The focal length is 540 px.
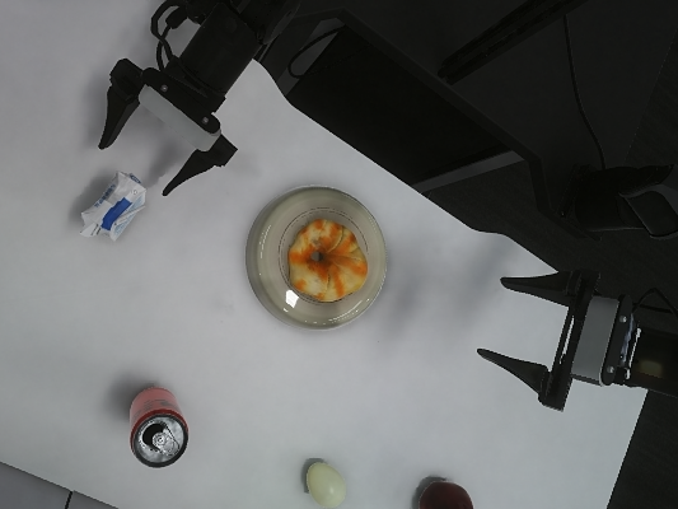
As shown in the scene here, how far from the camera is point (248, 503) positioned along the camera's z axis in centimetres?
71.6

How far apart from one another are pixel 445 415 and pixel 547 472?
0.728ft

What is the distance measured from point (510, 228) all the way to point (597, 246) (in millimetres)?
381

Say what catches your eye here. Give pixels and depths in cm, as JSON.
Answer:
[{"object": "red soda can", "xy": [152, 409], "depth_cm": 56.0}, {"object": "pale egg", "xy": [326, 477], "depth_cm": 71.4}]

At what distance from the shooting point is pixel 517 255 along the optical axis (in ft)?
2.940

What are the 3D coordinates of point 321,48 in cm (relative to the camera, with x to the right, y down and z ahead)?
(-3.1, -36.0, 94.5)

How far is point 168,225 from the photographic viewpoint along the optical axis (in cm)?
69.7

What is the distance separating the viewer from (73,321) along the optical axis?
25.64 inches

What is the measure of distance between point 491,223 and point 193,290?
4.254ft

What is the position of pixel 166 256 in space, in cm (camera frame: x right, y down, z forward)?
(-22.3, 0.2, 69.4)

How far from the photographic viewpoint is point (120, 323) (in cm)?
67.0

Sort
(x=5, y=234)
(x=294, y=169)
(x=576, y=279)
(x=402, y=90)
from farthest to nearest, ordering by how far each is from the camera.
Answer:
1. (x=402, y=90)
2. (x=294, y=169)
3. (x=5, y=234)
4. (x=576, y=279)

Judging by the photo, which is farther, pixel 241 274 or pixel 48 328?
pixel 241 274

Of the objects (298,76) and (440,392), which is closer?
(440,392)

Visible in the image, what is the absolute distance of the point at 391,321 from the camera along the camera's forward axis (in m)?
0.806

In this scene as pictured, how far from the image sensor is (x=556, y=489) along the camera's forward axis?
900 millimetres

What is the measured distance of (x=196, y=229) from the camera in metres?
0.710

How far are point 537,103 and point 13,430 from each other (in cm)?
88.6
